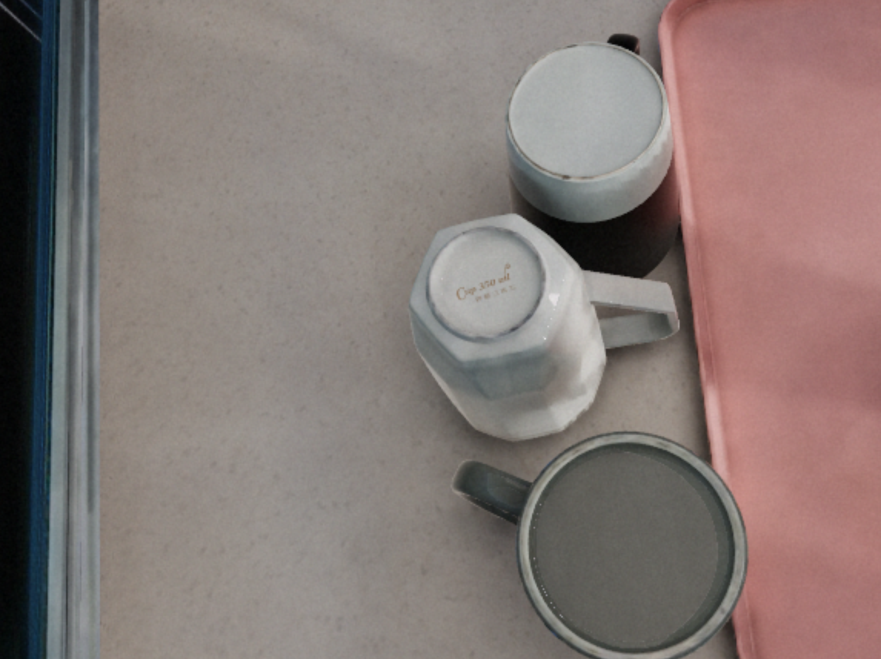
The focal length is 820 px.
Depth estimate for the white mug at (471, 307), please.
[1] 0.314 m
[2] 0.180 m
[3] 0.103 m
=> [1] 0.314 m
open gripper how much for the grey mug at (672, 538)?
[1] 0.075 m
[2] 0.297 m
[3] 0.592 m
[4] 0.149 m
=> [1] 0.075 m
What's the depth of the grey mug at (672, 538) in this frame?
[1] 0.594 m
[2] 0.273 m
[3] 0.403 m
=> [2] 0.273 m
